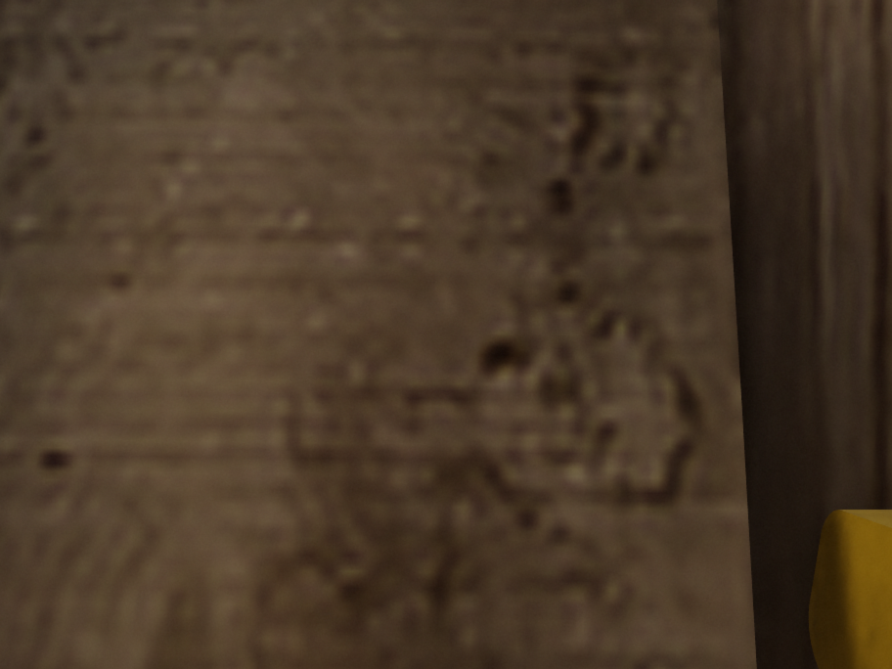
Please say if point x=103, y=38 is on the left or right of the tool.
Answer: left
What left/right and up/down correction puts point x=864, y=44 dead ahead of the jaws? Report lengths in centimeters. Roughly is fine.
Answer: right by 7 cm and up by 5 cm
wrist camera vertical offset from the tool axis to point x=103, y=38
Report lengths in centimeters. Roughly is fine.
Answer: up by 5 cm
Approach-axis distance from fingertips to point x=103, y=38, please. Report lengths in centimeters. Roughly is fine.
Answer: 2 cm
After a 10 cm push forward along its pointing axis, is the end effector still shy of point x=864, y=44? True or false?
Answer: false
